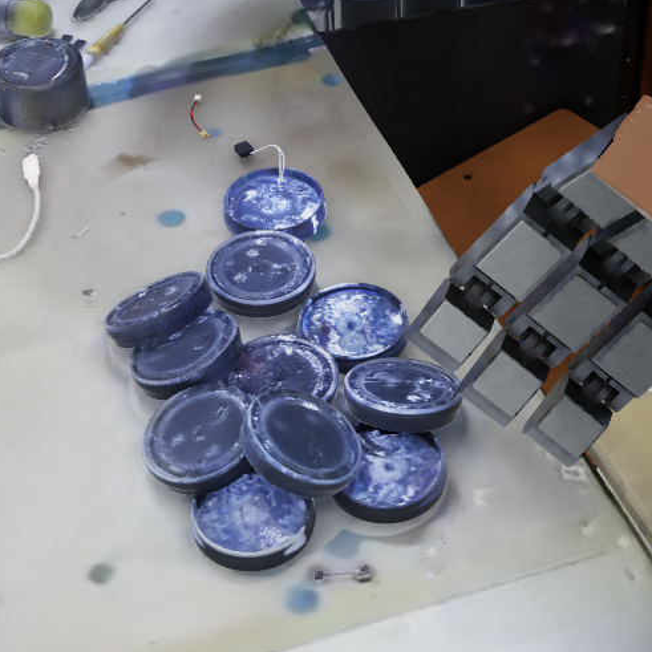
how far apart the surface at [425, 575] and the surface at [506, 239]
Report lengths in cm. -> 17.7
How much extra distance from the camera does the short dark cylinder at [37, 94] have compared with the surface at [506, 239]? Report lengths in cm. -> 31.5
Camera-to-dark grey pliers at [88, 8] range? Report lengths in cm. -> 116.7
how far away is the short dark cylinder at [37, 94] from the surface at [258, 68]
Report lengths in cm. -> 15.9
